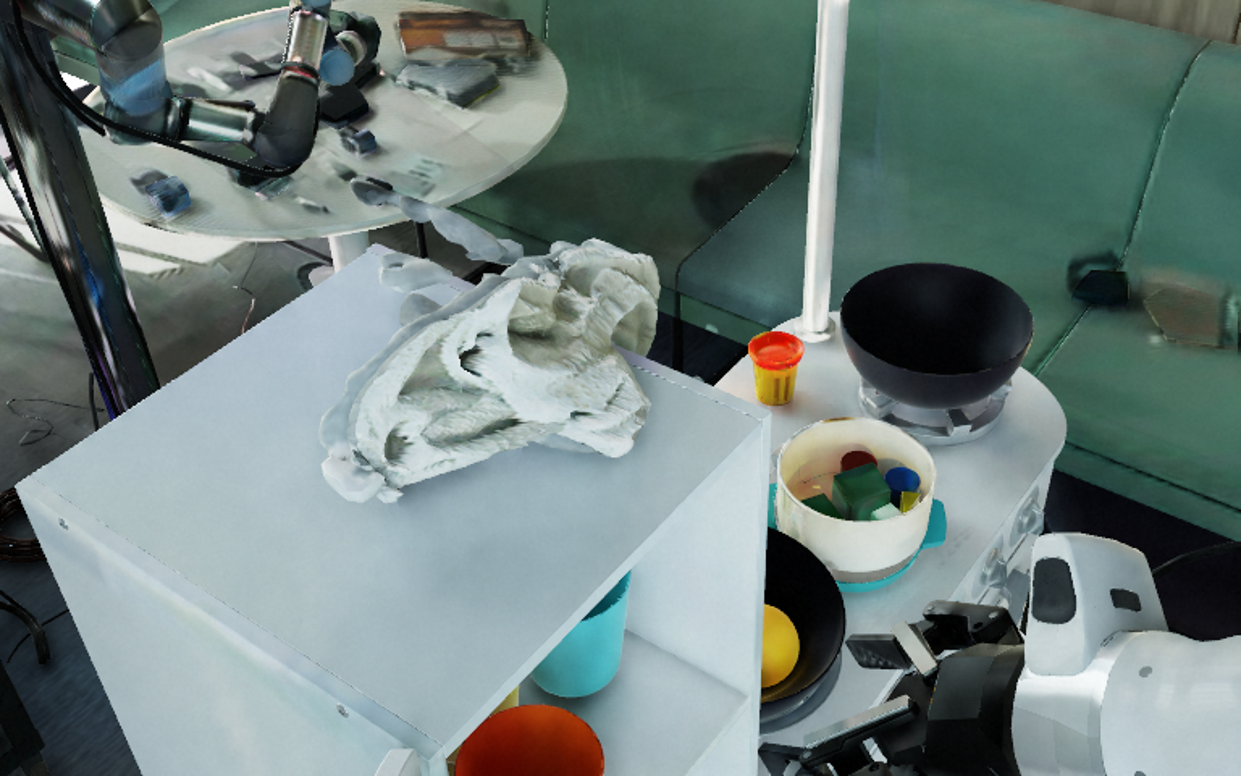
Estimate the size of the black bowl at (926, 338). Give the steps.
Actual span ≈ 17.1 cm
Edges: (842, 336), (1032, 336)
Apparent span = 1032 - 842 = 190 px
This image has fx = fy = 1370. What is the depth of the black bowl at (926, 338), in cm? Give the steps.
Depth = focal length * actual span / apparent span = 1370 * 17.1 / 190 = 123.3 cm
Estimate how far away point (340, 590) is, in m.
0.609
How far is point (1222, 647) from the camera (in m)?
0.563
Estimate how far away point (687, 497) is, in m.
0.646
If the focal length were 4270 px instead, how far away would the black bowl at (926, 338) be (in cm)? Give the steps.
Depth = focal length * actual span / apparent span = 4270 * 17.1 / 190 = 384.3 cm
